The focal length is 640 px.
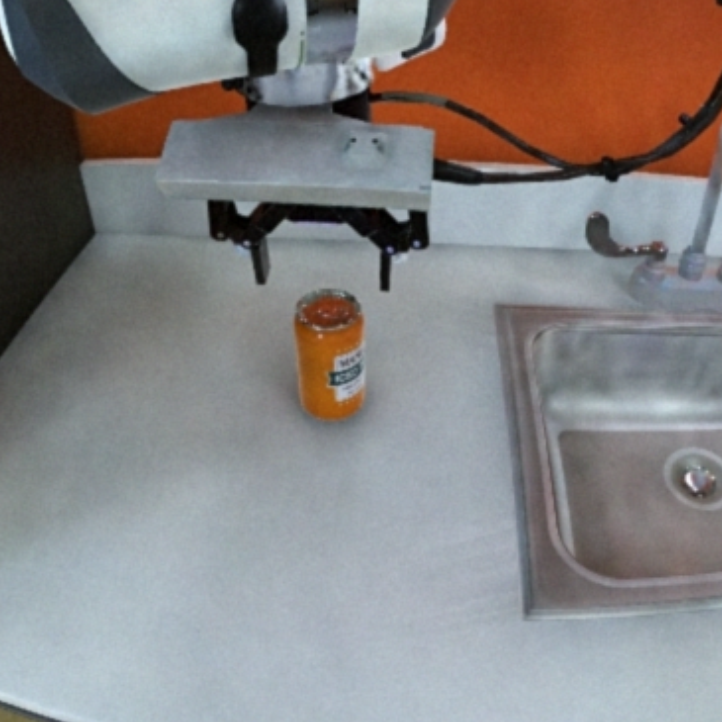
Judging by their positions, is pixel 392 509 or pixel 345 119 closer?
pixel 345 119

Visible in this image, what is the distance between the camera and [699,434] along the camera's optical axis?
0.680 meters

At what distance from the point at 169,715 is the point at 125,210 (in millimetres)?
630

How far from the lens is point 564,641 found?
398 millimetres

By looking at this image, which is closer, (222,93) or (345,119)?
(345,119)

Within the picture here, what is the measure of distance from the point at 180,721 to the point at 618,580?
1.030 feet

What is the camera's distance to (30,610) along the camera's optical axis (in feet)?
1.331

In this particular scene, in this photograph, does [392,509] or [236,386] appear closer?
[392,509]

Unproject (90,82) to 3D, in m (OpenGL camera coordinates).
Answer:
(-0.093, 0.094, -0.190)

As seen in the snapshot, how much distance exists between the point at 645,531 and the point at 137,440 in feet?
1.614

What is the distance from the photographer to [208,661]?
15.34 inches

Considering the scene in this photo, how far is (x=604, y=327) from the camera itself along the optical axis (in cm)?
65.4

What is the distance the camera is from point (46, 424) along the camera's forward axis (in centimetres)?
54.7

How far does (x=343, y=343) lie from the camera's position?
499 millimetres

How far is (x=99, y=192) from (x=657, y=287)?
2.283 ft

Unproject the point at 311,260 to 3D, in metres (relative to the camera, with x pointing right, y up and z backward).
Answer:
(-0.059, 0.120, -0.754)

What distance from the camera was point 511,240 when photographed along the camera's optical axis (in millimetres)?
770
